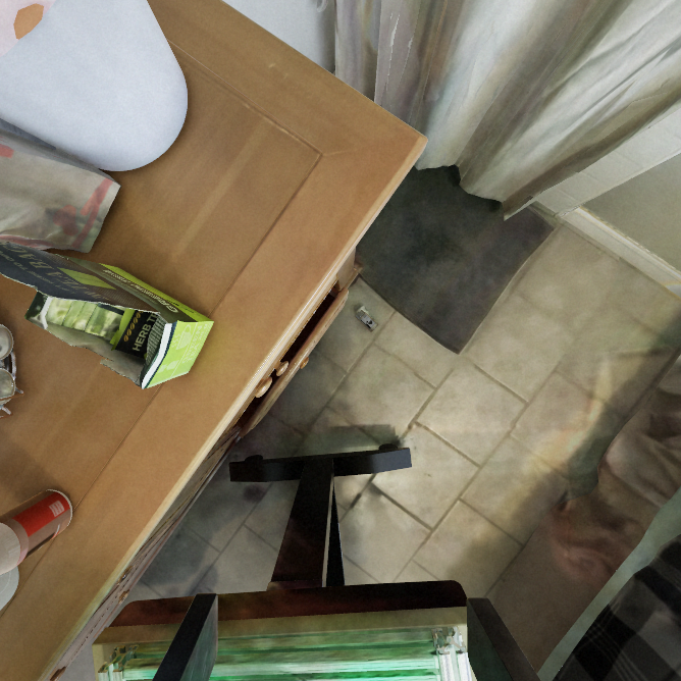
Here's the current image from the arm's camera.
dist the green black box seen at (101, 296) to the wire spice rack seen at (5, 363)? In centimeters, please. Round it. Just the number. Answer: 27
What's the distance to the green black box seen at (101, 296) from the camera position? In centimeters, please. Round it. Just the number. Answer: 22
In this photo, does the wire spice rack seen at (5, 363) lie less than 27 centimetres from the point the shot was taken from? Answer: no
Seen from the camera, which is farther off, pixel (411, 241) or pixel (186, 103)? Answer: pixel (411, 241)
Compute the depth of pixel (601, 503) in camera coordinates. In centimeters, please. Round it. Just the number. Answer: 115
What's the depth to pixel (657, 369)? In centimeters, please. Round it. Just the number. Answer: 123
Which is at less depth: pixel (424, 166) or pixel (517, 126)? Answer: pixel (517, 126)
